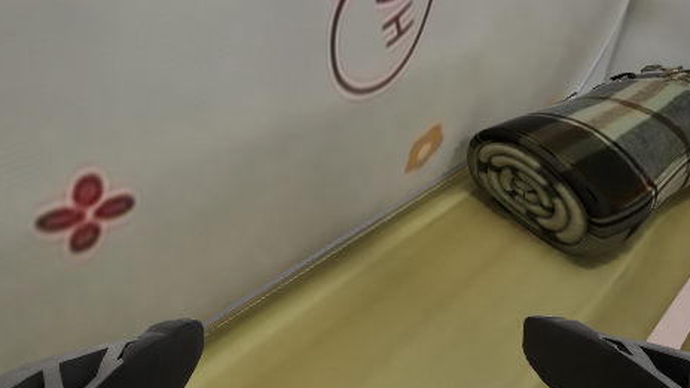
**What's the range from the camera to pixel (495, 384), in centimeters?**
28.8cm

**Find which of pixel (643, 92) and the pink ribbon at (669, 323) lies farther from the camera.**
pixel (643, 92)

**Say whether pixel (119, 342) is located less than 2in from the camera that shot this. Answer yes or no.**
no

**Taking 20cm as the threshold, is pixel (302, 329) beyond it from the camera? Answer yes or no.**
yes

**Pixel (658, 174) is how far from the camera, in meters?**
0.383m

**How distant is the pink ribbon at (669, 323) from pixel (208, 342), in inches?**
11.7in

